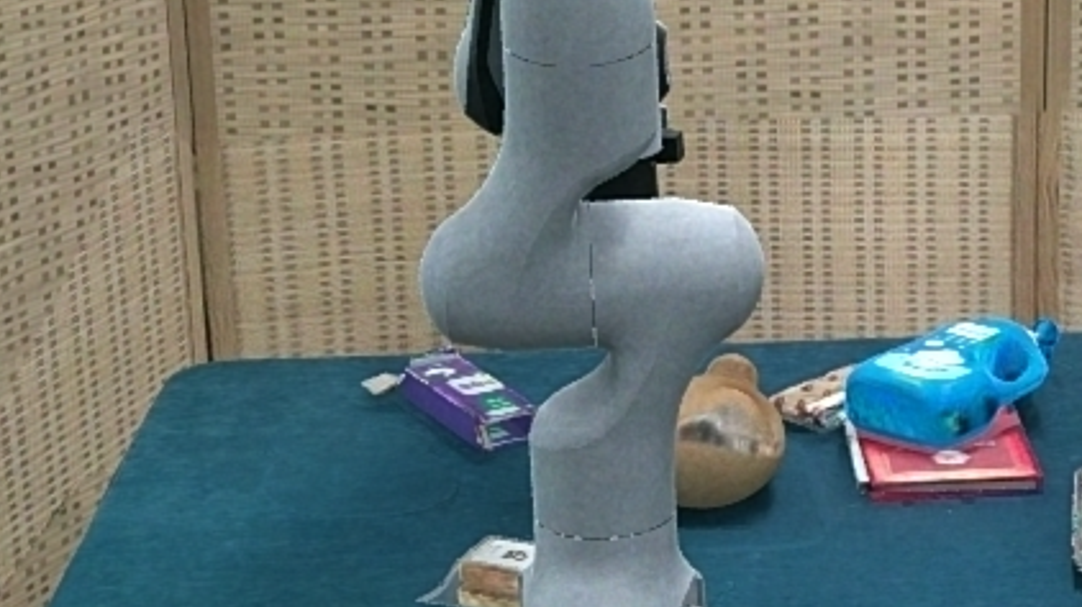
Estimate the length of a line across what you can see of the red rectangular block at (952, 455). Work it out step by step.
True span ≈ 16.9 cm
Edges: (853, 464), (1030, 448)
Span in pixels = √((1030 - 853)² + (464 - 448)²) = 178 px
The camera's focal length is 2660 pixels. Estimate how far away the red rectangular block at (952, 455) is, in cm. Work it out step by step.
Distance from the camera = focal length × true span / span in pixels = 2660 × 16.9 / 178 = 252.6 cm
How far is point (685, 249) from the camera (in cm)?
195.3
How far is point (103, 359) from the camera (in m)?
2.987
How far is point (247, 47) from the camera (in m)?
3.043
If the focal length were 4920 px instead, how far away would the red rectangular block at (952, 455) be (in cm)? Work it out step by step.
Distance from the camera = focal length × true span / span in pixels = 4920 × 16.9 / 178 = 467.1 cm
